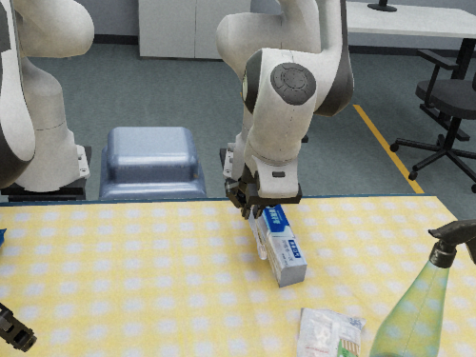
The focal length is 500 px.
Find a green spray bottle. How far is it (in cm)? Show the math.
Location: (415, 320)
Edge pixels: (385, 316), (440, 338)
Size in the image = √((440 − 385)² + (338 − 316)²) = 59 px
Actual size ≈ 8.2 cm
Depth = focal length × actual size / size in the image = 500 × 8.2 / 59 = 69.5 cm
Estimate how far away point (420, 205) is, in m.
1.254
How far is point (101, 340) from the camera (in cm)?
79.6
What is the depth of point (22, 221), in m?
1.026
